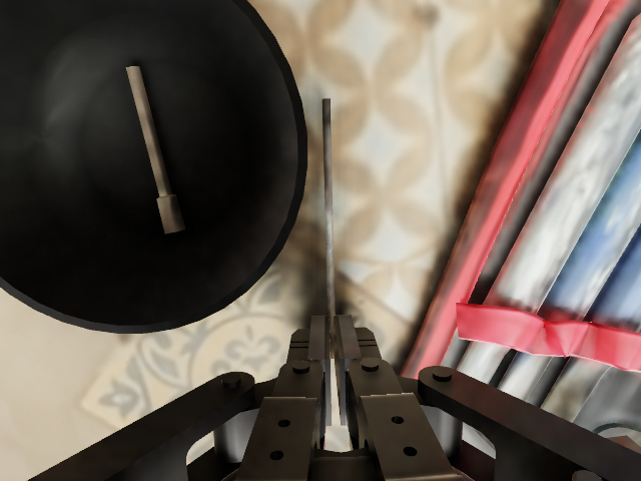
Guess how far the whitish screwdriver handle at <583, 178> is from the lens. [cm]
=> Roughly 13.4 centimetres.
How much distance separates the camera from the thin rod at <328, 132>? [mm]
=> Roughly 141 millimetres.
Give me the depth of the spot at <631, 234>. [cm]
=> Roughly 14.0 centimetres.
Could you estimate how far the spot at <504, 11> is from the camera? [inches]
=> Roughly 5.4 inches.
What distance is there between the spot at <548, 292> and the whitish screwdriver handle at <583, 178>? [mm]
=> Roughly 40 millimetres.
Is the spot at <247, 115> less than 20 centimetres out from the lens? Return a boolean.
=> True
